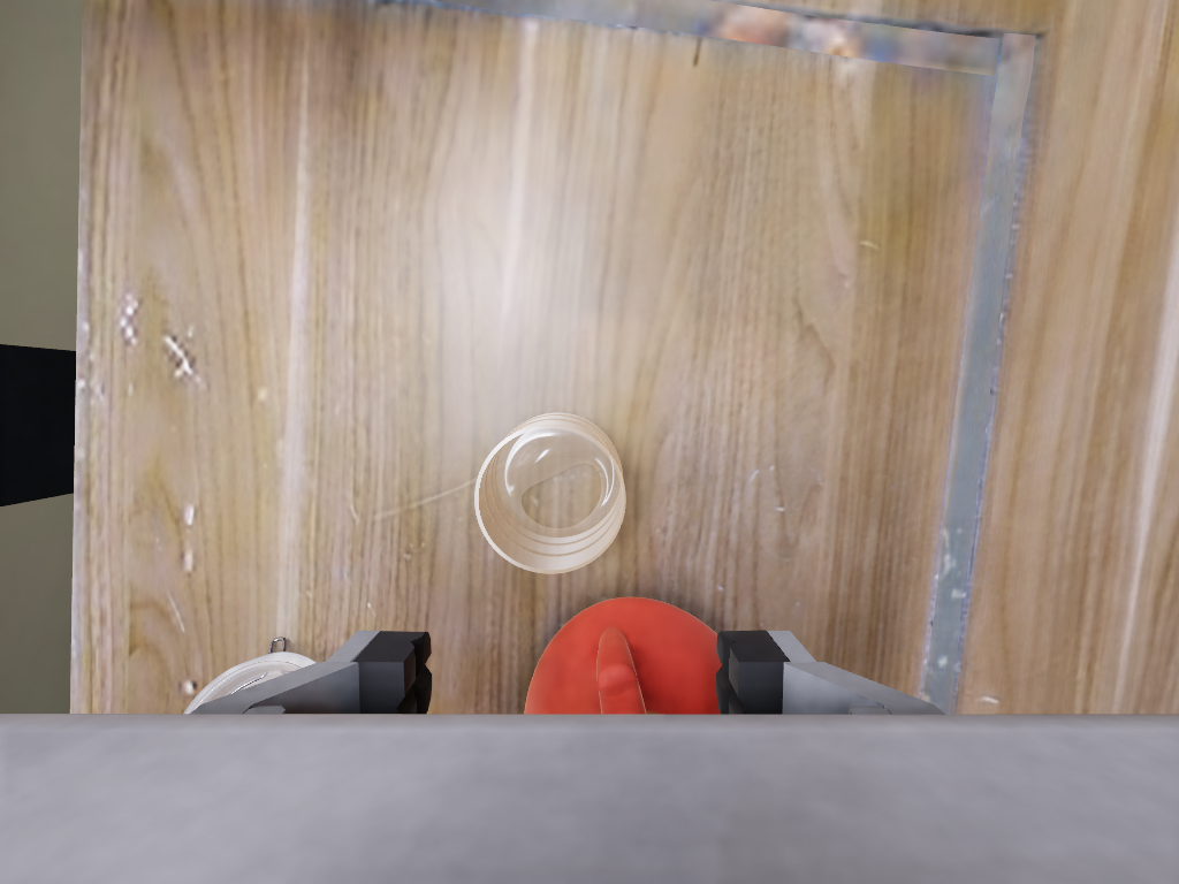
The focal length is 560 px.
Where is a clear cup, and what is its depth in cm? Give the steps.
Location: (539, 549)
Endpoints: (497, 551), (610, 439)
Apparent span = √((610 − 497)² + (551 − 439)²) = 159 px
Actual span ≈ 6.8 cm
Distance = focal length × actual span / apparent span = 560 × 6.8 / 159 = 23.9 cm
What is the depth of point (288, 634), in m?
0.300
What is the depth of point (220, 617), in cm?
29.9
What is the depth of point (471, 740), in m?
0.063
